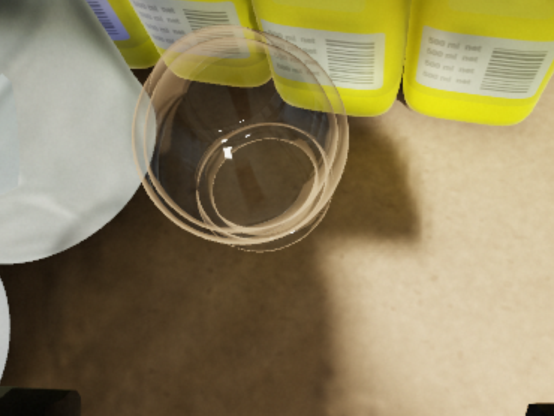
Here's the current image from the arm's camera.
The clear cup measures 68 millimeters across.
